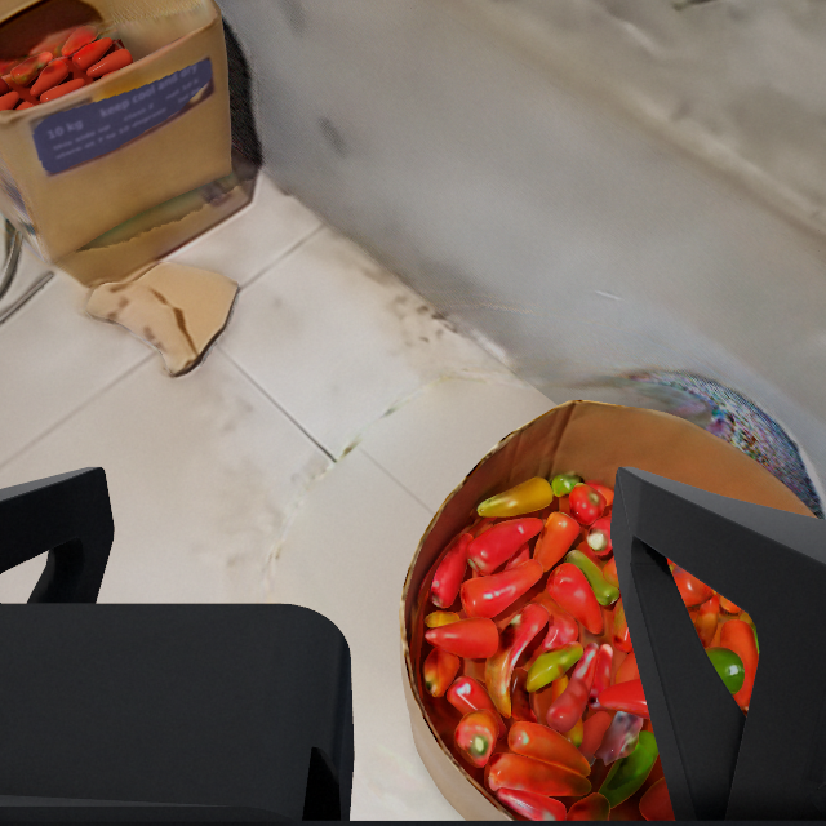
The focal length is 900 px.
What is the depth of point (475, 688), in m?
0.802
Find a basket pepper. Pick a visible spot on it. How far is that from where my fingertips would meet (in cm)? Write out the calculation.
Where the fingertips would meet: pixel (361, 499), depth ≈ 16.0 cm
Basket pepper: pixel (501, 673), depth ≈ 80.4 cm
Forward = object depth − fingertip depth = 80.4 − 16.0 = 64.4 cm
Right of the fingertips ≈ 8.8 cm
Down from the fingertips ≈ 21.8 cm
Total distance = √(forward² + right² + down²) = √(64.4² + 8.8² + 21.8²) = 68.6 cm
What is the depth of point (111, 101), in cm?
100.2
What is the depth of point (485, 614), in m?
0.830
